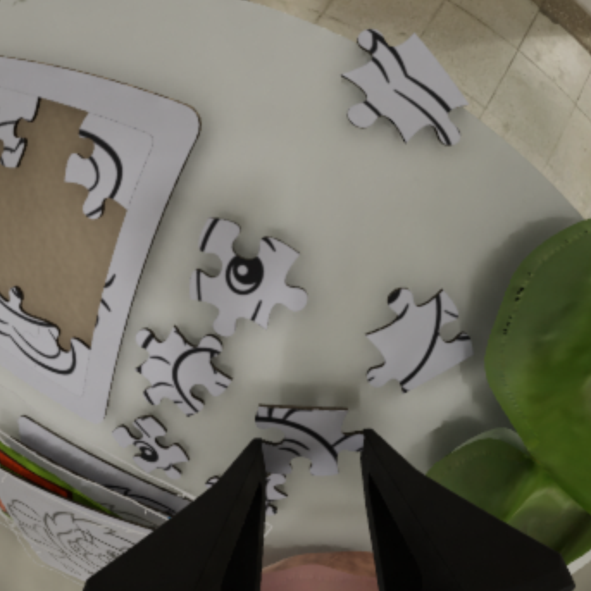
### I'm wondering how far the spot at (221, 491) is from the spot at (474, 478). Report lengths in millimeters.
approx. 81mm

### Given 40mm, is the spot at (429, 55) nearer the camera than that? (Y/N)
N

### Quick one: the spot at (221, 491) or the spot at (74, 167), which is farther out from the camera?
the spot at (74, 167)

### Looking at this photo, what's the depth of the spot at (578, 531) in millimeters?
approx. 96mm

### How much distance lies between the spot at (68, 100) and the spot at (74, 167), point to point in millimeters?
approx. 24mm

### In this picture, how far from the camera is the spot at (109, 178) in millimeters?
approx. 93mm

